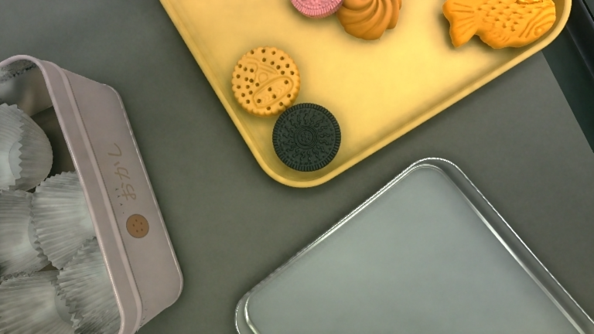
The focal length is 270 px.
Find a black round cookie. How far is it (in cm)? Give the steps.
Location: (316, 132)
Edges: (272, 137), (341, 137)
Span in the image = 341 - 272 = 69 px
Physical span ≈ 4.6 cm
Distance from the camera = focal length * physical span / span in the image = 270 * 4.6 / 69 = 18.0 cm
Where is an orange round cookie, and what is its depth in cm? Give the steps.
Location: (258, 86)
Edges: (266, 46), (266, 117)
Span in the image = 117 - 46 = 71 px
Physical span ≈ 4.9 cm
Distance from the camera = focal length * physical span / span in the image = 270 * 4.9 / 71 = 18.6 cm
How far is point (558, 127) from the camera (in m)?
0.18
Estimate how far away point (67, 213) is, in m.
0.20
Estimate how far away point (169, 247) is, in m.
0.20
